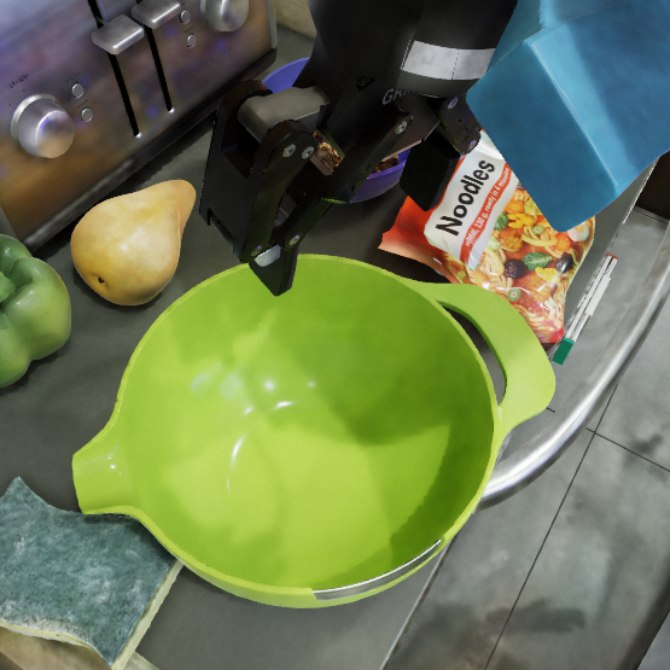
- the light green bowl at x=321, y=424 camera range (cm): 46.0
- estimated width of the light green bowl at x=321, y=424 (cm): 19.2
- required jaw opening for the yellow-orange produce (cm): 6.5
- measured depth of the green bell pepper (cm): 41.1
